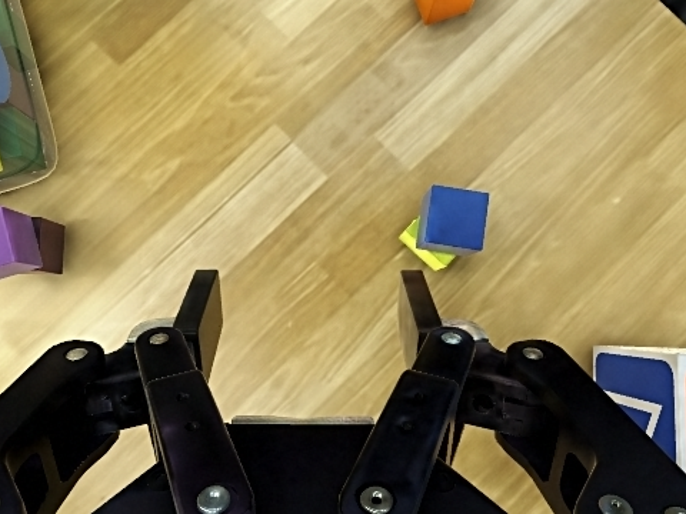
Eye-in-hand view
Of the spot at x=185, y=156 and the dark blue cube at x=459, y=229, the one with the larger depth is the spot at x=185, y=156.
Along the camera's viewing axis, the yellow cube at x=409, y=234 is 11 inches out.
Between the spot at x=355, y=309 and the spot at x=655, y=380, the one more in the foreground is the spot at x=655, y=380.
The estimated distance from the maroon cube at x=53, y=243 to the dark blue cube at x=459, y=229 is 8 inches.
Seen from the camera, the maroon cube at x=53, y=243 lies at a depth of 11 inches.
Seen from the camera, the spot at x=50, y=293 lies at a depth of 11 inches.
